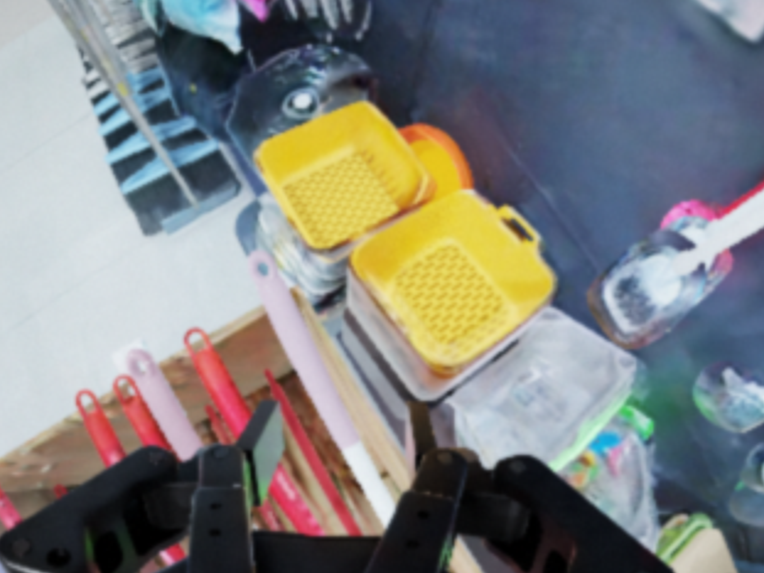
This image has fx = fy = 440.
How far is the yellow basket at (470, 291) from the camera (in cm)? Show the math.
True span ≈ 20.3 cm
Edge pixels: (415, 211), (508, 333)
Span in the image = √((508 - 415)² + (333 - 211)²) = 153 px
Depth = focal length × true span / span in the image = 440 × 20.3 / 153 = 58.4 cm
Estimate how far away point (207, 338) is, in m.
0.290
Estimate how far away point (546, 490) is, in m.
0.091
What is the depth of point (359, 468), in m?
0.304
